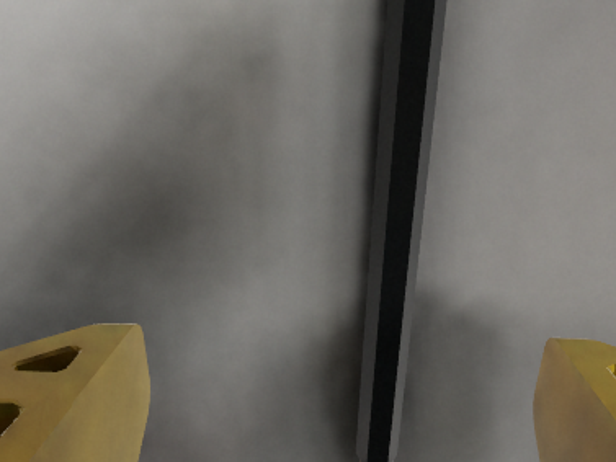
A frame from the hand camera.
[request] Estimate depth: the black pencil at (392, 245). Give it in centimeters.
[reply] 11.5 centimeters
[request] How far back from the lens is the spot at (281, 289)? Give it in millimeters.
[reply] 129 millimeters
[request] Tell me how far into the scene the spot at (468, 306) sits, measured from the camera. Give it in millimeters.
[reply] 129 millimeters
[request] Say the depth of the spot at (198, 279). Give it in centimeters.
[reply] 12.9 centimeters
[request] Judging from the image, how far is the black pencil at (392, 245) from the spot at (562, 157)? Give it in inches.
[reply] 1.1 inches
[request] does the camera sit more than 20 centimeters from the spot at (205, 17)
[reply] No
